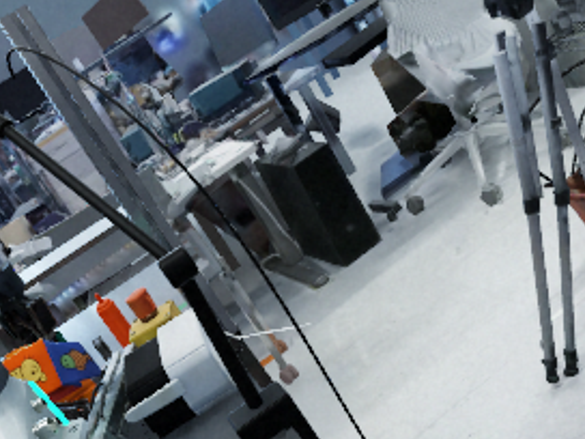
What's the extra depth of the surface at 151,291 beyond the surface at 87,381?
About 0.43 metres

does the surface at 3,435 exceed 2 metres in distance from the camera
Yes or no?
No

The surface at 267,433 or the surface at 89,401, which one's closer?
The surface at 267,433

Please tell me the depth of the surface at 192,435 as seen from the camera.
About 1.03 metres

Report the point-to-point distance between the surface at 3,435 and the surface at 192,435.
About 0.22 metres

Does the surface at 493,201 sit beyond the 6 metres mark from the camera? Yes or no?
No

